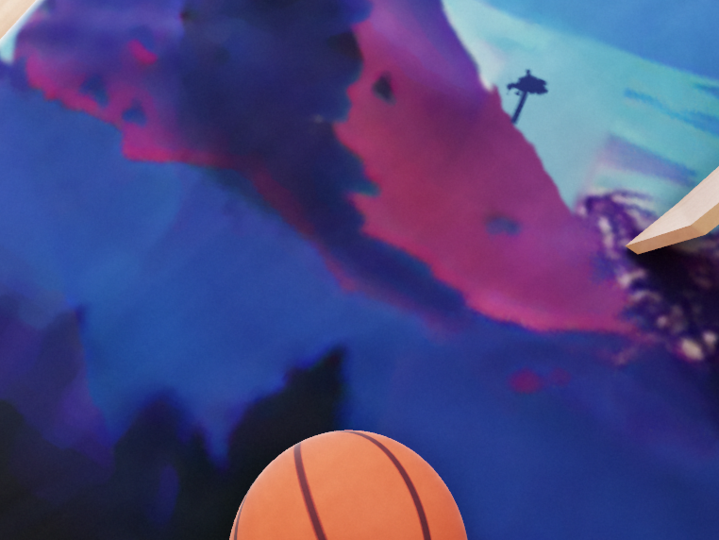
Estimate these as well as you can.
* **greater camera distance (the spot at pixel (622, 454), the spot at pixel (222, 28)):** the spot at pixel (222, 28)
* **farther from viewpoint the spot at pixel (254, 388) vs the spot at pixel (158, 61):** the spot at pixel (158, 61)
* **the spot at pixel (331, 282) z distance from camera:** 19.8 centimetres
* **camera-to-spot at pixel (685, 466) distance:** 18.5 centimetres
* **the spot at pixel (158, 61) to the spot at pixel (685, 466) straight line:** 23.9 centimetres
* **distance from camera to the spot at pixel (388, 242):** 20.3 centimetres
